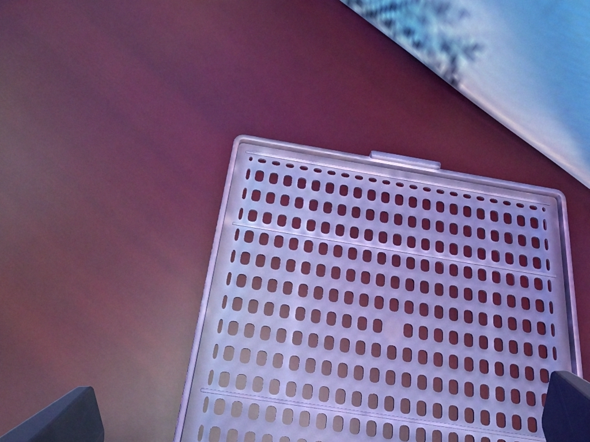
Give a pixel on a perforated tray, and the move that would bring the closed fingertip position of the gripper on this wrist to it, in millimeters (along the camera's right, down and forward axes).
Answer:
[378,168], offset (32, -59, 131)

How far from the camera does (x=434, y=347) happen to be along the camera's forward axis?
0.213 metres

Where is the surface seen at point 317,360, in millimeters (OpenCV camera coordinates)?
(8, 51, 205)

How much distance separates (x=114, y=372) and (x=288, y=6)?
0.189 meters

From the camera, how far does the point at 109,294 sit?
0.207 metres

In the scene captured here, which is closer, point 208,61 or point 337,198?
point 337,198

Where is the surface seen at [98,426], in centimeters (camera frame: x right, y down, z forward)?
(-4.0, 4.2, 11.3)

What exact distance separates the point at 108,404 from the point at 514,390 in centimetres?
14.9

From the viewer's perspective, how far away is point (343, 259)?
0.731 ft

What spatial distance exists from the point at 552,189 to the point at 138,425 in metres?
0.195

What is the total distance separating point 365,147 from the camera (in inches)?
9.77

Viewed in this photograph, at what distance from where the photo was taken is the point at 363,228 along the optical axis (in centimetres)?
23.0

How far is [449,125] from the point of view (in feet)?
0.851

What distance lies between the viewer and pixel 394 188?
23.9 cm

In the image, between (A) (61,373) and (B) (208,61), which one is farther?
(B) (208,61)

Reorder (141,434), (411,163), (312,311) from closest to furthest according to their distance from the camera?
1. (141,434)
2. (312,311)
3. (411,163)

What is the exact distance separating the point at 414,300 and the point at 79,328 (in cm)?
12.6

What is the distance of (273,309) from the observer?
0.691ft
